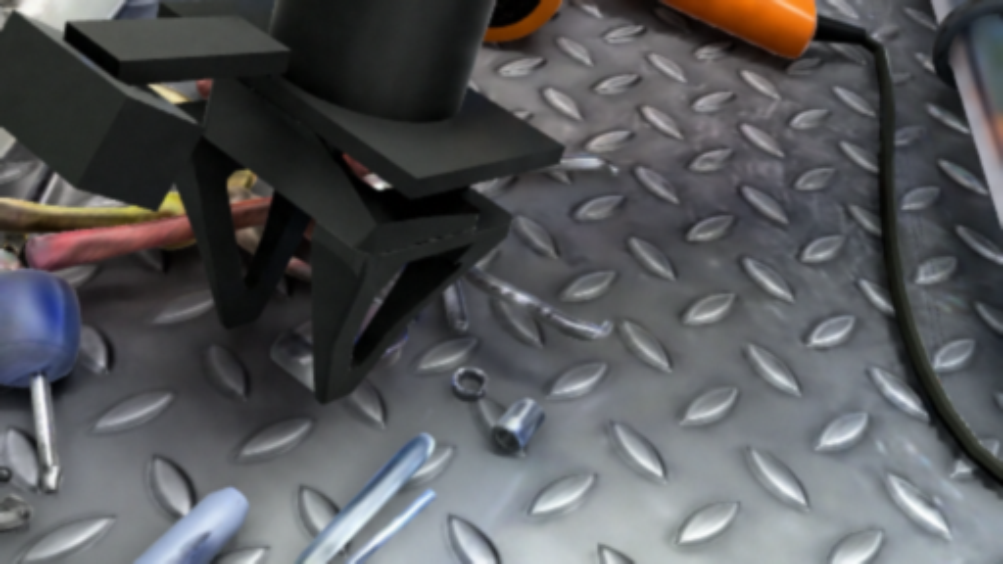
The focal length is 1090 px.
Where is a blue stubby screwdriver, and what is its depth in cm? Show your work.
Position in the image: (46, 308)
Edges: (41, 270), (41, 477)
Size in the image = 477 - 270 = 207 px
Physical size ≈ 6.5 cm
Distance from the camera = focal length * physical size / size in the image = 1090 * 6.5 / 207 = 34.2 cm
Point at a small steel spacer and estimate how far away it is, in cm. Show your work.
Position in the image: (524, 412)
Edges: (500, 446), (536, 403)
Size in the image = sqrt((536 - 500)^2 + (446 - 403)^2) = 56 px
Physical size ≈ 1.8 cm
Distance from the camera = focal length * physical size / size in the image = 1090 * 1.8 / 56 = 35.0 cm
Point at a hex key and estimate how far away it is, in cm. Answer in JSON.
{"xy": [10, 504], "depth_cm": 31.2}
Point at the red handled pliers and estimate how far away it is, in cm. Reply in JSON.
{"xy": [165, 230], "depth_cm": 37.2}
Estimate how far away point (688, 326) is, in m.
0.402
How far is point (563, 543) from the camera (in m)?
0.329
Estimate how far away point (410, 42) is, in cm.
27.6
